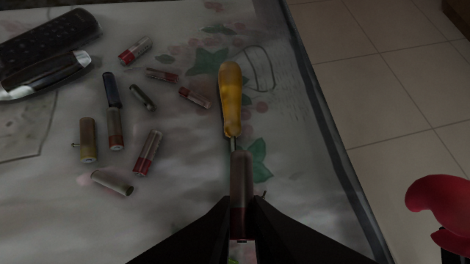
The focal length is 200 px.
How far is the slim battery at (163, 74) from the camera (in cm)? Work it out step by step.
Actual size ~ 4.6 cm
Edge pixels: (144, 70), (179, 79)
Size in pixels = sqrt((179 - 144)**2 + (79 - 70)**2) = 36 px
Distance from the camera = focal length * actual size / size in pixels = 200 * 4.6 / 36 = 25.6 cm
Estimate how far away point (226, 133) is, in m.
0.226
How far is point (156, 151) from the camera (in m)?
0.222
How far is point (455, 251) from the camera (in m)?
0.120
